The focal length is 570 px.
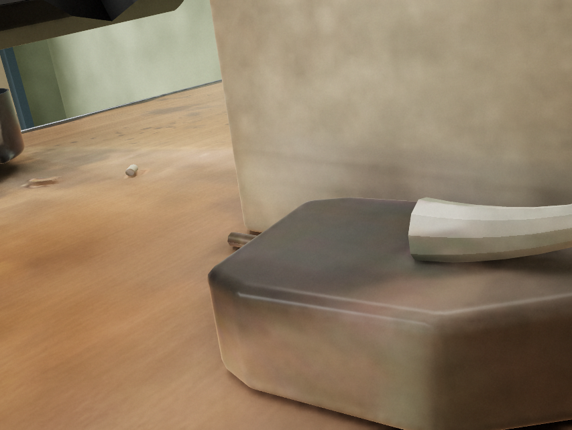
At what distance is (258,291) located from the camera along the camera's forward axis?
5.19 inches

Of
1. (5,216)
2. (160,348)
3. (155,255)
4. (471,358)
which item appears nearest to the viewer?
(471,358)

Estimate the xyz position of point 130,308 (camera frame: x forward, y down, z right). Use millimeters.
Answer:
(197, 32, -53)

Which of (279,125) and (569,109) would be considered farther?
(279,125)

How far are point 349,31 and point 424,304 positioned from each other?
0.10 meters

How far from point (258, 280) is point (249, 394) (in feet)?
0.10

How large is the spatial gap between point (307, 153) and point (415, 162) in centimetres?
4.3

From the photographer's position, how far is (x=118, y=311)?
19.6 centimetres

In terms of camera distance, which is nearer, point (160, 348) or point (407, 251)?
point (407, 251)

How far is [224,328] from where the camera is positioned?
0.474 feet

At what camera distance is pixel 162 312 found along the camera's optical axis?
0.19 m

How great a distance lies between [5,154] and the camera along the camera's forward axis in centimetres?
39.2

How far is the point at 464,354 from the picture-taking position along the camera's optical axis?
112 millimetres

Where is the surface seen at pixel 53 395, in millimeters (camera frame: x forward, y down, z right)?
(155, 48, -62)

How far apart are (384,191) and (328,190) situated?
0.02m

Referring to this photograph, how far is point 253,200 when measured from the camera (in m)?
0.24

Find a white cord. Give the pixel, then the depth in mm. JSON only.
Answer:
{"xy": [471, 230], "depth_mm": 124}

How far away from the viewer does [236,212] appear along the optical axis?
276 mm
